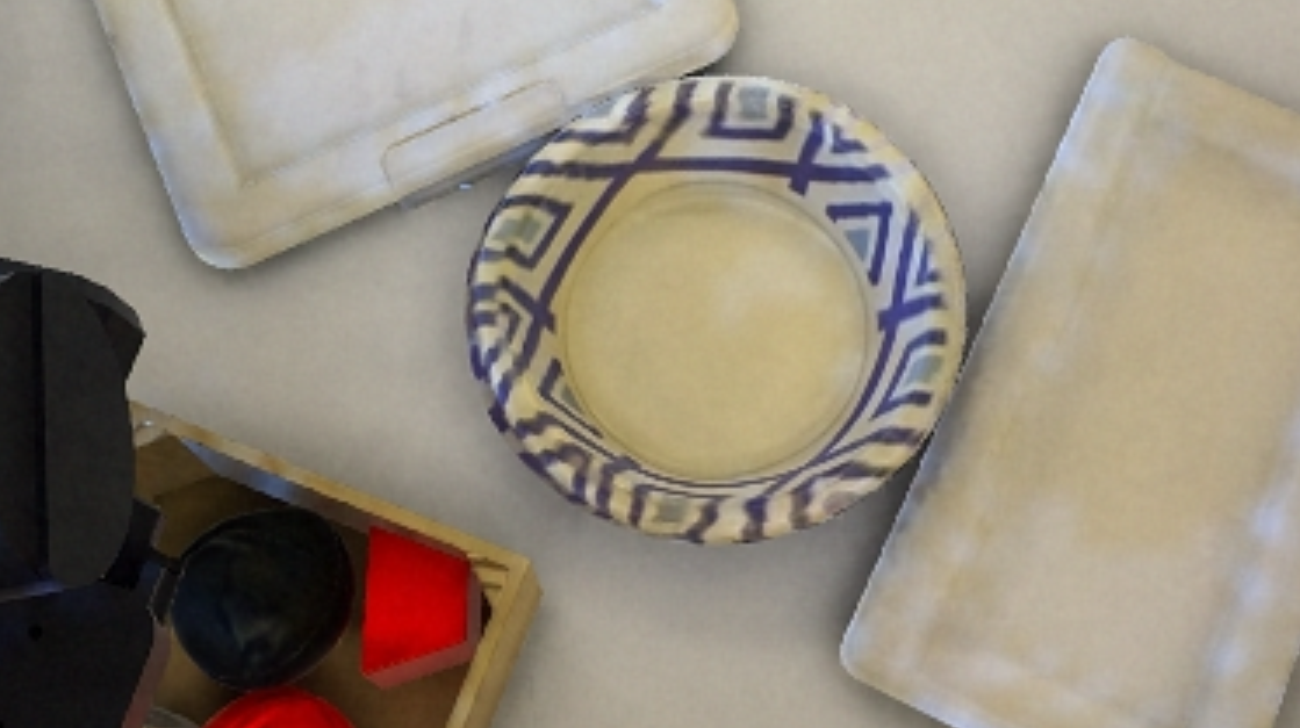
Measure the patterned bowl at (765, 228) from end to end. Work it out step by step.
Real size: about 15.2 cm
Endpoints: (545, 483), (890, 139)
Size in pixels = sqrt((890 - 545)^2 + (483 - 139)^2) = 487 px
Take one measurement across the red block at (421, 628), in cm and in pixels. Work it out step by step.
Real size: about 4.0 cm
Endpoints: (418, 675), (427, 546)
Size in pixels = sqrt((427 - 418)^2 + (675 - 546)^2) = 129 px
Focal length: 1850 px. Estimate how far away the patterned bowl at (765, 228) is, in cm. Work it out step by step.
Distance = focal length * real size / size in pixels = 1850 * 15.2 / 487 = 57.7 cm
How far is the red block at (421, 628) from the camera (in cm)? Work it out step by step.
Distance = focal length * real size / size in pixels = 1850 * 4.0 / 129 = 57.4 cm
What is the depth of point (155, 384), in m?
0.611
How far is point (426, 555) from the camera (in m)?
0.542
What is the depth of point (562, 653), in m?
0.571
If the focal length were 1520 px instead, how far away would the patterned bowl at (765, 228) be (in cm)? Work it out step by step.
Distance = focal length * real size / size in pixels = 1520 * 15.2 / 487 = 47.4 cm
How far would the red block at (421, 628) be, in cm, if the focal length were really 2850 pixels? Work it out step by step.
Distance = focal length * real size / size in pixels = 2850 * 4.0 / 129 = 88.4 cm
